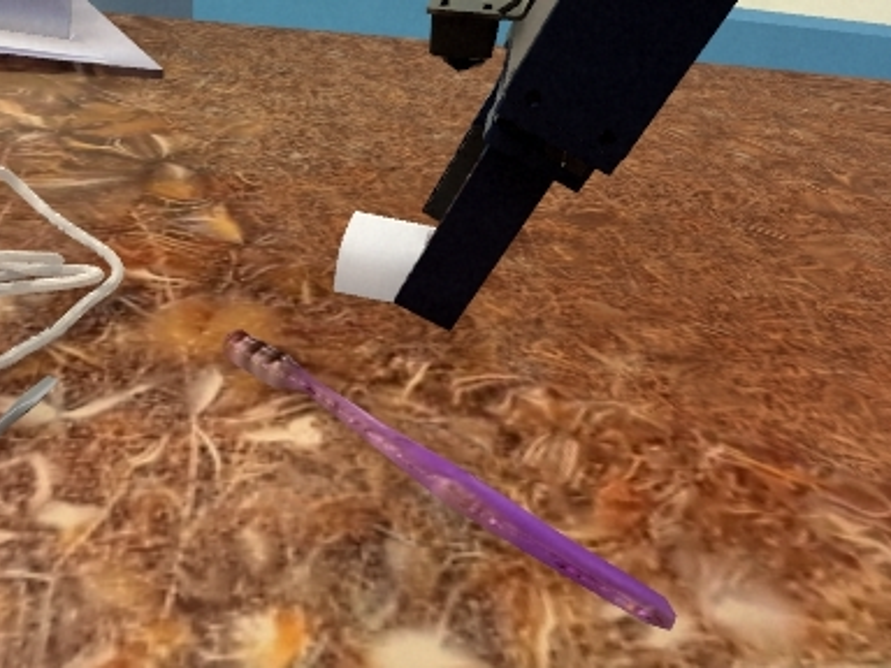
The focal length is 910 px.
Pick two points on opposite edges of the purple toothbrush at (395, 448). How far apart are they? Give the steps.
True size ≈ 18.2 cm
Endpoints: (223, 337), (672, 626)
Size in the image = sqrt((672 - 223)^2 + (626 - 337)^2) = 534 px
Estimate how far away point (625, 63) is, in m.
0.270
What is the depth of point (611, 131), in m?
0.282
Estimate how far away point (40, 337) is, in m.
0.337
